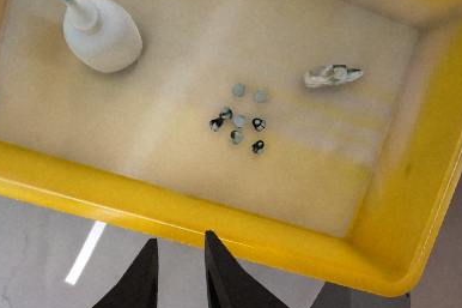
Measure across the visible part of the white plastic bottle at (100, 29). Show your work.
Physical size ≈ 4.7 cm
Edges: (64, 33), (136, 26)
Apparent size = sqrt((136 - 64)^2 + (33 - 26)^2) = 72 px
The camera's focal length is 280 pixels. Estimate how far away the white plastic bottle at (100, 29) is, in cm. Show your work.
Distance from the camera = focal length * physical size / apparent size = 280 * 4.7 / 72 = 18.3 cm
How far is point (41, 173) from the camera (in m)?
0.197
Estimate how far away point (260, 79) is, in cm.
23.9
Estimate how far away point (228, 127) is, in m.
0.242
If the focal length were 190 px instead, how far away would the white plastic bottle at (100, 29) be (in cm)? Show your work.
Distance from the camera = focal length * physical size / apparent size = 190 * 4.7 / 72 = 12.4 cm
